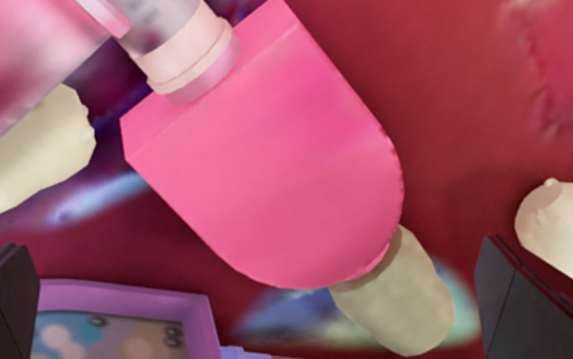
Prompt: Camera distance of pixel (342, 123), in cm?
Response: I'd estimate 22 cm.

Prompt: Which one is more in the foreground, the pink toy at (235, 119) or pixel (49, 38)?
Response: That would be pixel (49, 38).

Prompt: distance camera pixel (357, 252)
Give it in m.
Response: Its depth is about 0.24 m.

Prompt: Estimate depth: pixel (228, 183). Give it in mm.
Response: Estimated at 223 mm.

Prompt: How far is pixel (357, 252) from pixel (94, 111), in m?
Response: I'd say 0.07 m.

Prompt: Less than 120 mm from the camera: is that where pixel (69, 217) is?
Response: No.

